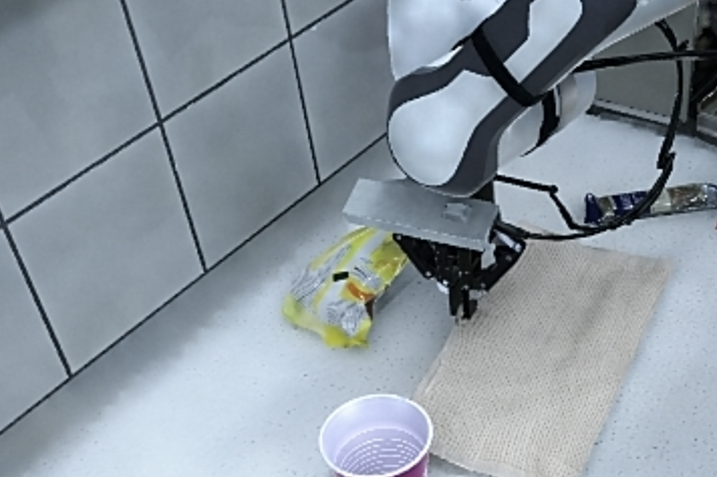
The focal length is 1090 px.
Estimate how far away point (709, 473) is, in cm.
94.2
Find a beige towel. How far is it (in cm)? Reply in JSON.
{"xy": [556, 363], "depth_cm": 105.7}
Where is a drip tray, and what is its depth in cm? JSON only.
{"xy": [709, 129], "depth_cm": 129.4}
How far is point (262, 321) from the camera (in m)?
1.182
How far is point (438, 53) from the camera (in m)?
0.864
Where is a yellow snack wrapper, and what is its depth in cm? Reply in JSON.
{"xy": [331, 304], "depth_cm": 113.1}
